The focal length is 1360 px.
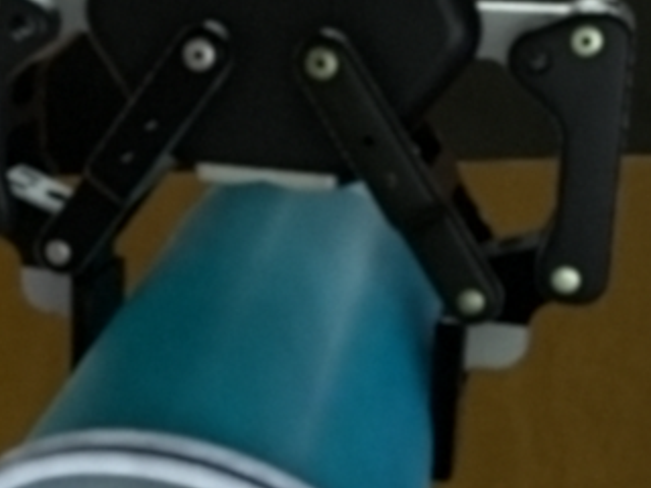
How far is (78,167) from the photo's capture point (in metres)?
0.995

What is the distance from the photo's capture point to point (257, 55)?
0.278 m

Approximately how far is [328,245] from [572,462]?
135 mm

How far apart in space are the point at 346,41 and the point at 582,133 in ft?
0.161

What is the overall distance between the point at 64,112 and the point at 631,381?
0.713 m

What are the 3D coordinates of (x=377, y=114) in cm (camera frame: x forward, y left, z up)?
(27.0, -1.0, 2.5)

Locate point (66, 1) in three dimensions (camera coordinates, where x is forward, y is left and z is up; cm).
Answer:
(29.0, 5.6, 5.3)

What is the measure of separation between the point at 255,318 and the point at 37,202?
65mm

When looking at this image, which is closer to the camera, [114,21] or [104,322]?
[114,21]

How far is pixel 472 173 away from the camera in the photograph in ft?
1.629

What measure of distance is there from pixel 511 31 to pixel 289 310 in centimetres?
7.1

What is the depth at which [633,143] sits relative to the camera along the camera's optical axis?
1693 mm

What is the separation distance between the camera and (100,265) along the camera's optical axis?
1.010ft

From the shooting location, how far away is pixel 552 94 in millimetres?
267

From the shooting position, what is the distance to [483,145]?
5.607ft

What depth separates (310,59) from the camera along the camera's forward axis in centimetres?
26.9

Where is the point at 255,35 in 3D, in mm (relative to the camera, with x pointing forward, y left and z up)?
(277, 14, 43)

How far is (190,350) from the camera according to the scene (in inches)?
10.25

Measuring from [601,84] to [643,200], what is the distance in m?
0.223
